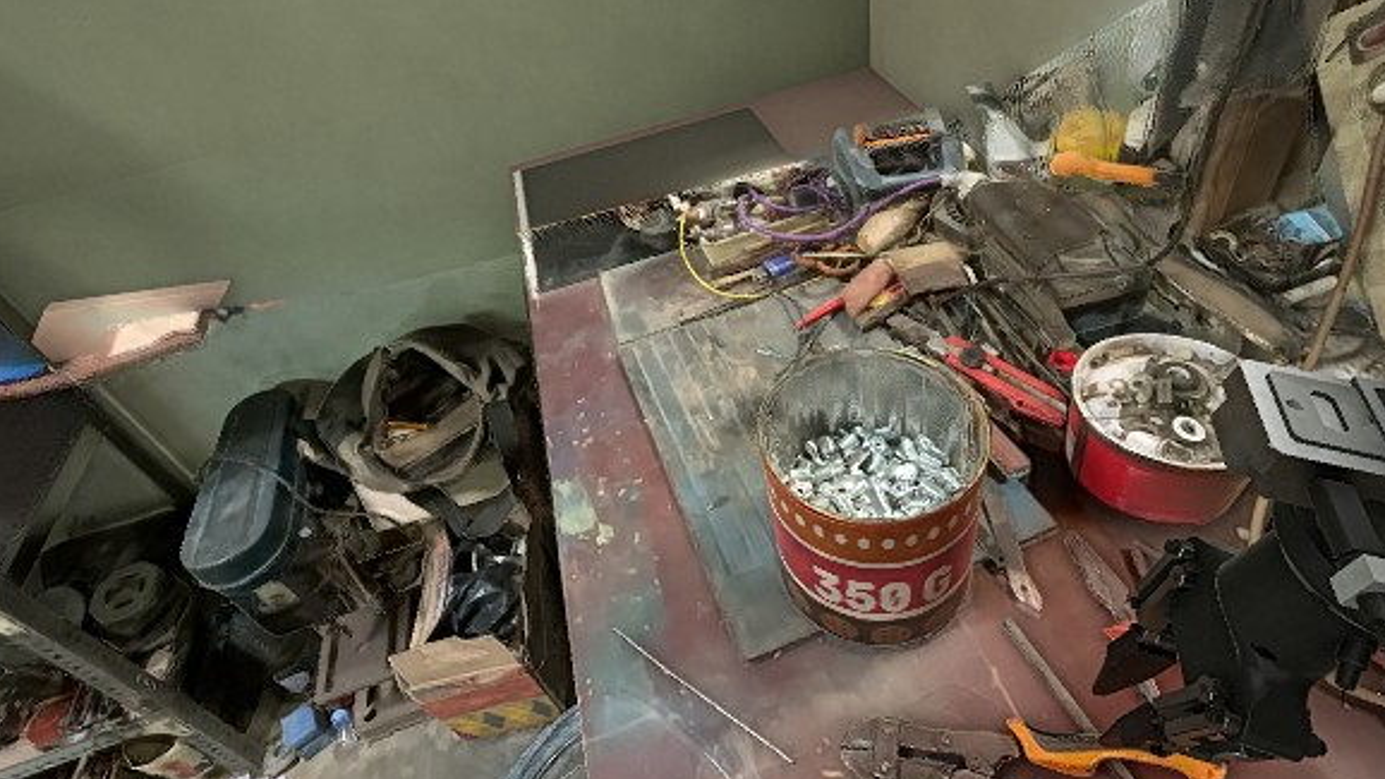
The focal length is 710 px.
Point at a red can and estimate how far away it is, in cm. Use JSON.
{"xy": [1201, 487], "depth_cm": 50.2}
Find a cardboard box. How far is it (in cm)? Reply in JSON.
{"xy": [480, 653], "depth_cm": 114.0}
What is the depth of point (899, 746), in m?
0.461
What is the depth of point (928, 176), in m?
0.845
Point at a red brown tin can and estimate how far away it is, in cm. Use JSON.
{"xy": [894, 602], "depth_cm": 46.9}
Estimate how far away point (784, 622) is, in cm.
53.7
